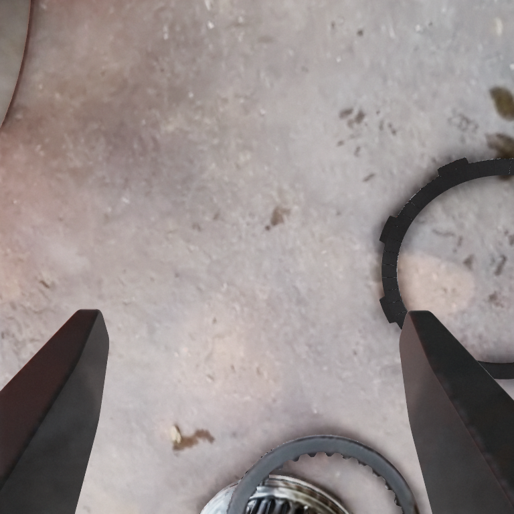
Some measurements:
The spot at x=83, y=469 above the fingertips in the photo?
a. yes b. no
b.
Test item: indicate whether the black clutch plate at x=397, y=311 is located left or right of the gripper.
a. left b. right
b.
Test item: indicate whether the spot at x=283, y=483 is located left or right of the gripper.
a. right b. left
a.
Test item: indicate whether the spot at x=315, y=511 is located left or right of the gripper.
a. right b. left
a.
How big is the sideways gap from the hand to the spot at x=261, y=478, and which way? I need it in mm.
right: 3 mm
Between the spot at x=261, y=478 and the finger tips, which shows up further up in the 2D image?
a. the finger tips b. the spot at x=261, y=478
a.
